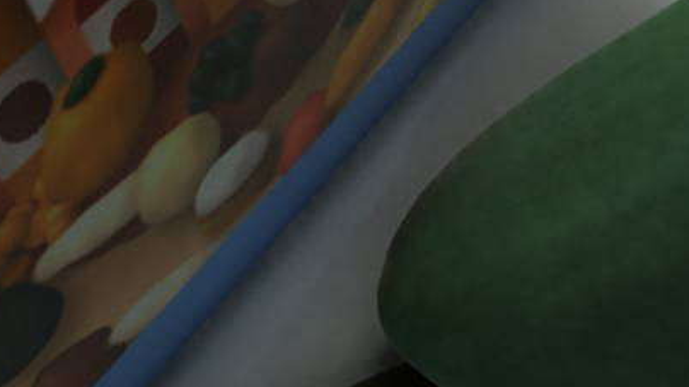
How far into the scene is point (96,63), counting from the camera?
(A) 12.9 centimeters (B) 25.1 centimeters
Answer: (A)
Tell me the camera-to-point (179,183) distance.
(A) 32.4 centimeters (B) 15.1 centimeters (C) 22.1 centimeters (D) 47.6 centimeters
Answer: (B)
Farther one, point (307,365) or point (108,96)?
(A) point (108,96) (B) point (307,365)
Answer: (B)
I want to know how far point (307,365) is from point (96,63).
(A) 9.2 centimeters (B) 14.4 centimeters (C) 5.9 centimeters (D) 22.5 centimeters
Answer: (C)
